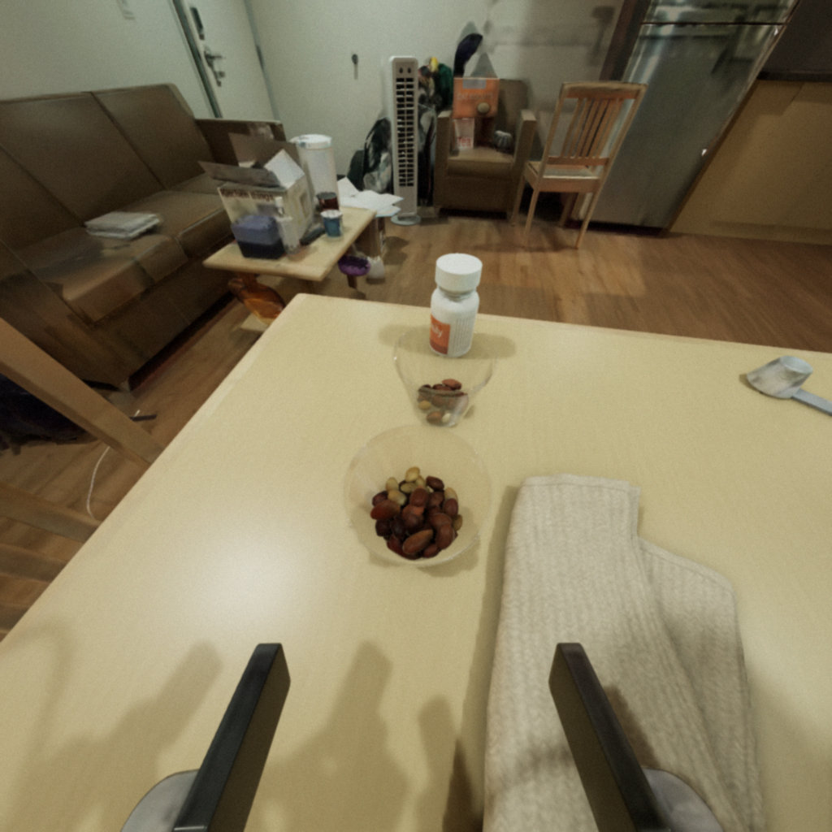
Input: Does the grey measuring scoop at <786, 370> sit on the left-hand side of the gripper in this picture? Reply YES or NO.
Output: NO.
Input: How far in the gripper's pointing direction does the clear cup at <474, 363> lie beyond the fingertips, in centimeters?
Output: 20.2 cm.
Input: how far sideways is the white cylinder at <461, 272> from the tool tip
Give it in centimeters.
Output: Right by 4.1 cm.
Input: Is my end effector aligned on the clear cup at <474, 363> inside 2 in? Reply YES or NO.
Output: NO.
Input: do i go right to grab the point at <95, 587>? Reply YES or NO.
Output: NO.
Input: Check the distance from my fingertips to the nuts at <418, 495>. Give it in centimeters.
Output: 9.3 cm.
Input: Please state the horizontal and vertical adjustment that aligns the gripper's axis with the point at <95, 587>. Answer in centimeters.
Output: Left by 21.5 cm / down by 6.6 cm.
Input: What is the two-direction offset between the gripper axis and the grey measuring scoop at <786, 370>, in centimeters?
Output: Right by 36.7 cm / up by 5.1 cm.
